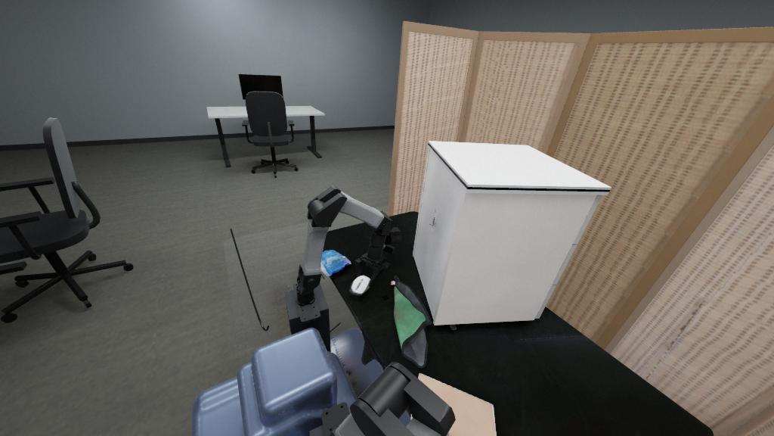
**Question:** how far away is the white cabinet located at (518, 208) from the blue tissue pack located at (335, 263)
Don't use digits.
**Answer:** seven hundred fifty-five millimetres

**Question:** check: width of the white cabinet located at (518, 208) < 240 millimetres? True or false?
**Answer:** false

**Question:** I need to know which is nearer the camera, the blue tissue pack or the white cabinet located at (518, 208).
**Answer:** the white cabinet

